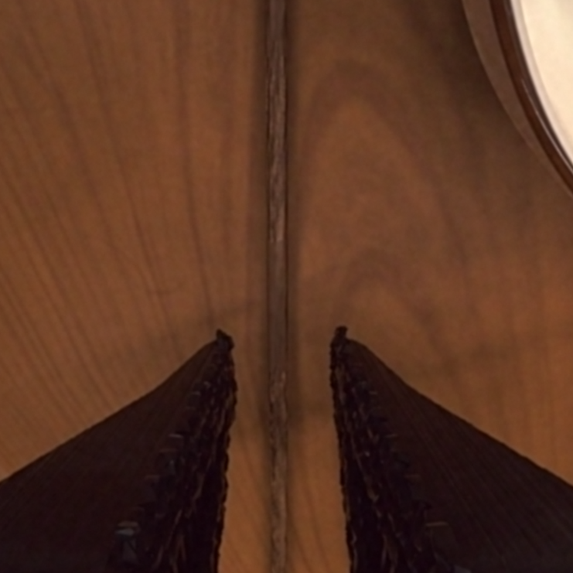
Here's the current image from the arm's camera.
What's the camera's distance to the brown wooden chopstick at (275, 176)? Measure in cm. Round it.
Roughly 13 centimetres

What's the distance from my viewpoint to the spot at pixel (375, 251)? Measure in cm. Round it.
Roughly 14 centimetres

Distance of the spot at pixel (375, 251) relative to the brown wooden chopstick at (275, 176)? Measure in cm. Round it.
Roughly 3 centimetres

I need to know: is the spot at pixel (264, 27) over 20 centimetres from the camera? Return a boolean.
False

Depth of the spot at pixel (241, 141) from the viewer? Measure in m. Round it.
Roughly 0.13 metres

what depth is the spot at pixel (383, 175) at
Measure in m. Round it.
Roughly 0.13 metres

